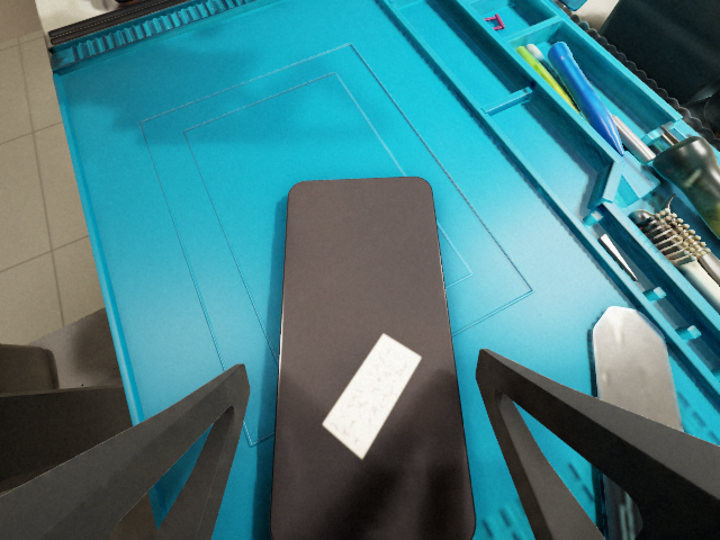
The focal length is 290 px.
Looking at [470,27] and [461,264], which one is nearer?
[461,264]

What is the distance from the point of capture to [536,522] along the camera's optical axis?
0.260 ft

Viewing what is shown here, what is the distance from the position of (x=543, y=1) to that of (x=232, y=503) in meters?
0.329

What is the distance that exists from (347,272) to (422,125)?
106 mm

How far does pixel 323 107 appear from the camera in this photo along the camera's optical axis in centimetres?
17.9

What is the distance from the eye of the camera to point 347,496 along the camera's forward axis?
106mm

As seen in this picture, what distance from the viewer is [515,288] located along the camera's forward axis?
0.140 metres

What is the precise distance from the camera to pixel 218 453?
0.295 ft

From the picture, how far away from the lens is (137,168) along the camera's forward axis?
16.8cm

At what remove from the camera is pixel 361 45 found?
0.196 m

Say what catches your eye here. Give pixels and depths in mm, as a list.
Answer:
- yellow black screwdriver (694, 158): 136 mm
- dark phone (334, 396): 117 mm
- toothbrush (675, 244): 135 mm

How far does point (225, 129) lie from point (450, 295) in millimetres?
163

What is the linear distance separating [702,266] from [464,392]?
0.131m

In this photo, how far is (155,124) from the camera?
0.178 m

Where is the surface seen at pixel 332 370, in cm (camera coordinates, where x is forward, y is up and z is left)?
(12.0, -4.2, 1.2)

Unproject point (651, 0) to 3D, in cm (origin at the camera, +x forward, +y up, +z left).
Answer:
(16.9, 15.9, -17.2)

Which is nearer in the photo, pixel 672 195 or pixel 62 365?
pixel 672 195
